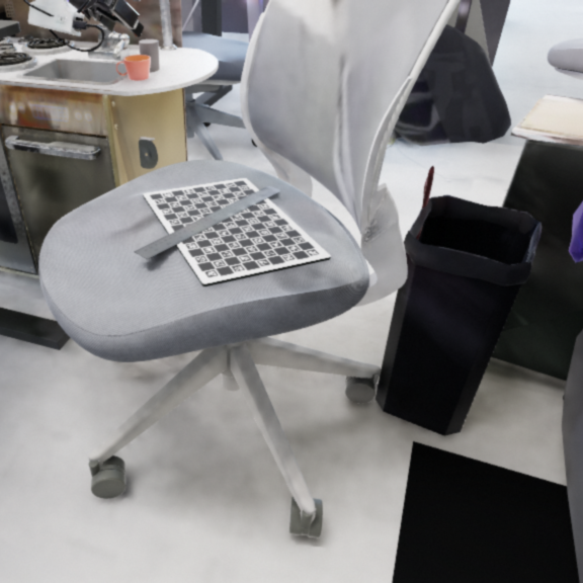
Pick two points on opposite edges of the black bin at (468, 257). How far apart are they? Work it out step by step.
Real size: about 45.0 cm
Opposite edges: (408, 422), (485, 205)
Size in pixels = sqrt((485 - 408)^2 + (422 - 205)^2) = 230 px
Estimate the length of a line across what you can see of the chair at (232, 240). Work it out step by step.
Real size: about 57.2 cm
Opposite edges: (73, 210), (407, 273)
Size in pixels = sqrt((407 - 73)^2 + (273 - 210)^2) = 340 px
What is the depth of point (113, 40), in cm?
130.0
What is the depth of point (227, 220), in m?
0.871
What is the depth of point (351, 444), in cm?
106.7
